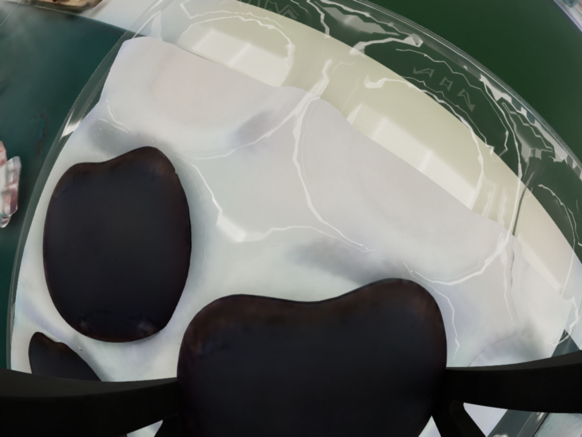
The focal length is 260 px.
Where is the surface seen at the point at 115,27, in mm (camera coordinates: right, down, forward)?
(-114, -123, 108)

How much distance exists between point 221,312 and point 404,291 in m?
0.046

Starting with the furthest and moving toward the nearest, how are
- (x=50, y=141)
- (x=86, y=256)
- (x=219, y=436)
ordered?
(x=50, y=141), (x=86, y=256), (x=219, y=436)

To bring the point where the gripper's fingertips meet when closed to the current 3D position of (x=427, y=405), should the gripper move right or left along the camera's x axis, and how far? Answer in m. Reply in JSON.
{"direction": "right", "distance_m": 0.034}

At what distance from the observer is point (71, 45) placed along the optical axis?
0.356 ft

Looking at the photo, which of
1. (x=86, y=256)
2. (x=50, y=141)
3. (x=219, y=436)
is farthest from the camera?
(x=50, y=141)

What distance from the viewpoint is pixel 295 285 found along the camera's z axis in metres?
0.088

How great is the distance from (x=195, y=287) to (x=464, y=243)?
4.08 inches

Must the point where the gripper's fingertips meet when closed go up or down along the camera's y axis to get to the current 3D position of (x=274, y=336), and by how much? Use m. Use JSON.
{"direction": "up", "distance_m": 0.029}

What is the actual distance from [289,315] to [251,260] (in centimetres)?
2.9

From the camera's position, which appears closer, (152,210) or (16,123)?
(152,210)

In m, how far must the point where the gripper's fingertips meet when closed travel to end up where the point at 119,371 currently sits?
0.080

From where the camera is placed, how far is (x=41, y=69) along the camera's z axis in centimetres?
10.8

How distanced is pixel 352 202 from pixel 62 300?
0.126 meters

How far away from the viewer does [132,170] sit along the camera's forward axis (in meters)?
0.083

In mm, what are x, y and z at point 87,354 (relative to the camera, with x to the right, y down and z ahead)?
(-90, 60, 78)

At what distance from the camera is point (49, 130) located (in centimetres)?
10.2

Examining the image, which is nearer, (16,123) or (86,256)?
(86,256)

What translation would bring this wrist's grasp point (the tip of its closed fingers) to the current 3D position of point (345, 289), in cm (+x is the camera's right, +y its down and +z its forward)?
(1.1, -3.1, 2.1)

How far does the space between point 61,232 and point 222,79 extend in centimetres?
9.5

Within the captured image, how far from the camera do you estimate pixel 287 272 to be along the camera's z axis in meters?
0.084

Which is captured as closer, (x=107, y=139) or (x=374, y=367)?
(x=374, y=367)

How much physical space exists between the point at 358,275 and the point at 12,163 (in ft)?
0.608

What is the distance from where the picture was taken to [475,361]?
0.079 m

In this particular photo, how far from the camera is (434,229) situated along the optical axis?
0.093 meters

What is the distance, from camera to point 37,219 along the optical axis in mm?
82

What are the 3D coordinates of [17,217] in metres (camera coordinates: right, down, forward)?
(-0.170, -0.001, 0.097)
